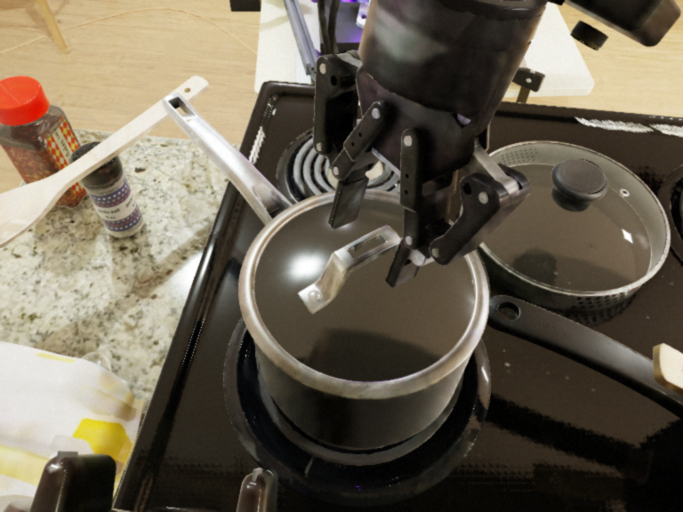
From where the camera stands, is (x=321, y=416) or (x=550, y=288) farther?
(x=550, y=288)

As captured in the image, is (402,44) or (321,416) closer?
(402,44)

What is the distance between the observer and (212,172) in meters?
0.711

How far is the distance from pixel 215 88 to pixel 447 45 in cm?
208.4

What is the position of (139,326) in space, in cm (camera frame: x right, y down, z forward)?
(-21.1, 7.4, 57.9)

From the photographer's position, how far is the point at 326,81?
314 millimetres

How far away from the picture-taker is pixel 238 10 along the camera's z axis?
1.199 m

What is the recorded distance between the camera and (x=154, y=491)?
0.433 meters

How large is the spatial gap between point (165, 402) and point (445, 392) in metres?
0.235

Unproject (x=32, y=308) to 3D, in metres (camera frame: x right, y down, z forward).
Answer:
(-0.329, 0.056, 0.590)

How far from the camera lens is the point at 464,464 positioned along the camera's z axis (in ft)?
1.466

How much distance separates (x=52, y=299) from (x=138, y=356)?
12.6 cm

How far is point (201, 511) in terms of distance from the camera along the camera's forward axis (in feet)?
1.392

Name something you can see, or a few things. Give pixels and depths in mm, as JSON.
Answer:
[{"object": "black cookware", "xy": [556, 338], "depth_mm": 413}, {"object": "wooden spoon", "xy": [25, 201], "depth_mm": 523}, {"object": "small spice jar", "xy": [120, 221], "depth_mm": 622}]

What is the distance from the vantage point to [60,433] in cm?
45.6

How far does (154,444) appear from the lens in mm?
447

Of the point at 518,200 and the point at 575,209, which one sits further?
the point at 575,209

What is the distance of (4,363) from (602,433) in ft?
1.702
